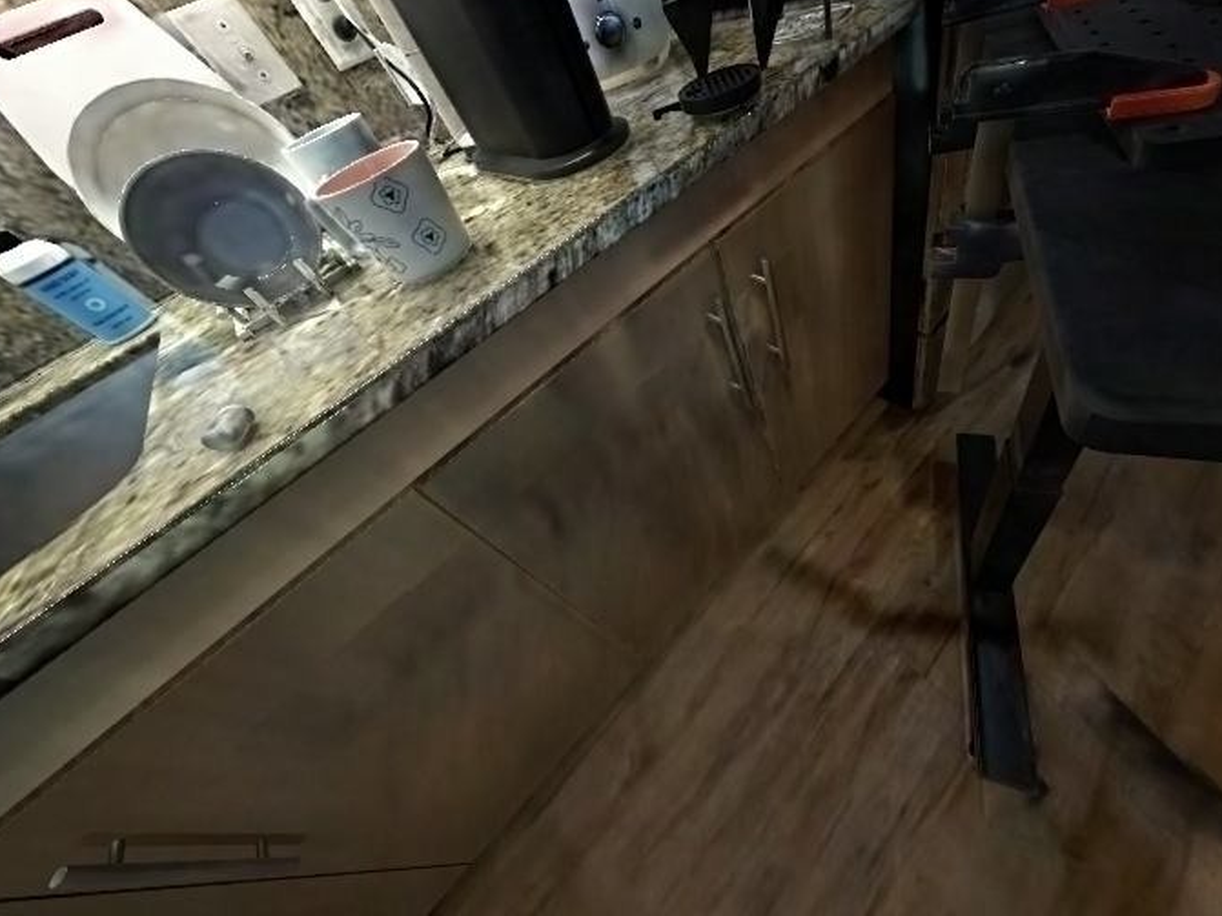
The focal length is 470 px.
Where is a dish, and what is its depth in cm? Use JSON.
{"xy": [190, 219], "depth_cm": 46.6}
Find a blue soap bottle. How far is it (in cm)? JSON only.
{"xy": [24, 259], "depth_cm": 53.6}
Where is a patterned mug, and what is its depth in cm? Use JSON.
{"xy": [390, 224], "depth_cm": 39.8}
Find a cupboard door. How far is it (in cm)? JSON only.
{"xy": [683, 439], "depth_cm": 68.7}
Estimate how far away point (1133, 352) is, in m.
0.167
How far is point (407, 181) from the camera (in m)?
0.390
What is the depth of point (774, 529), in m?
1.103
